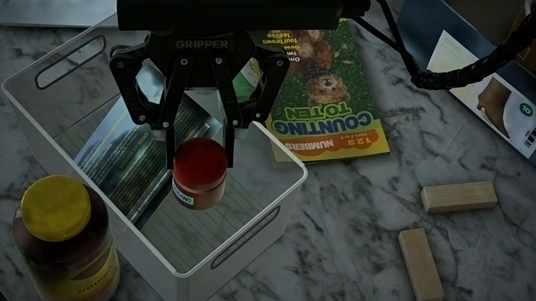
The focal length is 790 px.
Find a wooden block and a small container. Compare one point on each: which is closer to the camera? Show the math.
Wooden block: pixel (417, 248), depth: about 79.4 cm
Small container: pixel (212, 196), depth: about 65.3 cm
Comparison: 65.3 < 79.4
Closer to the camera: small container
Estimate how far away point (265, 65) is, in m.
0.607
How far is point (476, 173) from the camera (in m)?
0.864
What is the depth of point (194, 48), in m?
0.592
